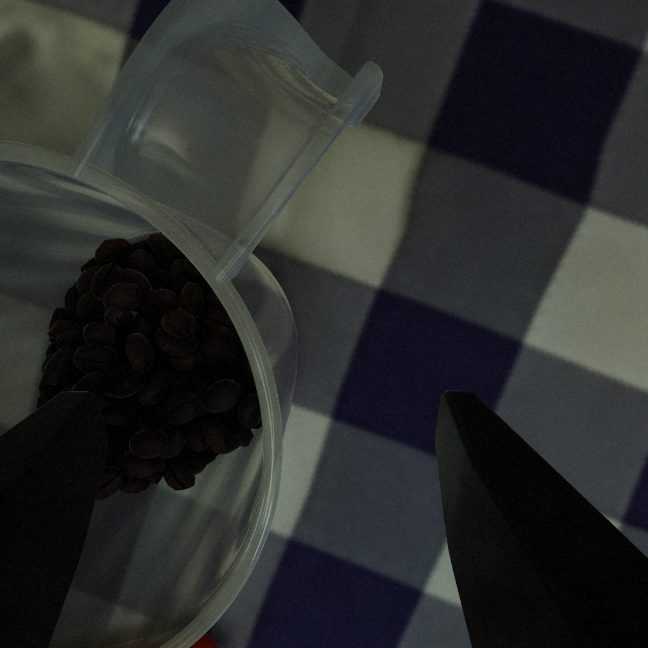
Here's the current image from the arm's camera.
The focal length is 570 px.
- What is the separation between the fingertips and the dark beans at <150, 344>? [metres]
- about 0.068 m
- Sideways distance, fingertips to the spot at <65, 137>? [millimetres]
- 65 mm to the left
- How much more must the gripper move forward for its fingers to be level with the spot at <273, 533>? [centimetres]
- about 4.8 cm
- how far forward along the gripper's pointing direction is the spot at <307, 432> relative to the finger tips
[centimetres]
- about 6.1 cm
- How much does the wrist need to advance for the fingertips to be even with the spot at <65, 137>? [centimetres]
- about 10.3 cm
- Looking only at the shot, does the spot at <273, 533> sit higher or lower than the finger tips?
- lower
